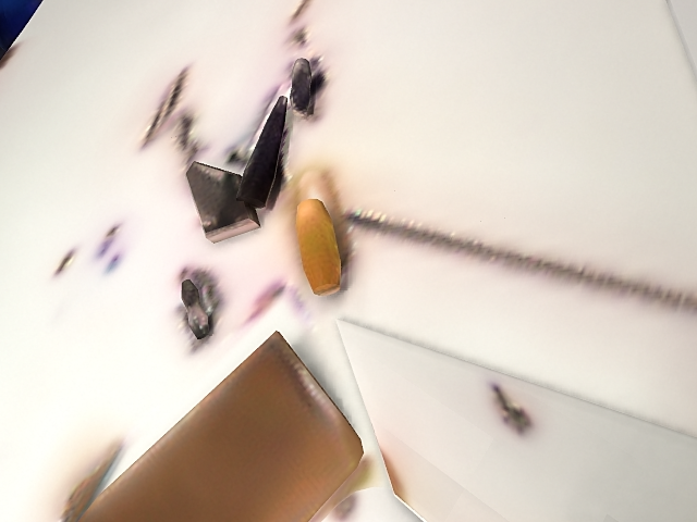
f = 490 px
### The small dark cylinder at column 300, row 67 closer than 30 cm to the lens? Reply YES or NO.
NO

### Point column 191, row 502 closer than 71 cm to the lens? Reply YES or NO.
YES

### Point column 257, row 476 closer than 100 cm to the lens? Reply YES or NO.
YES

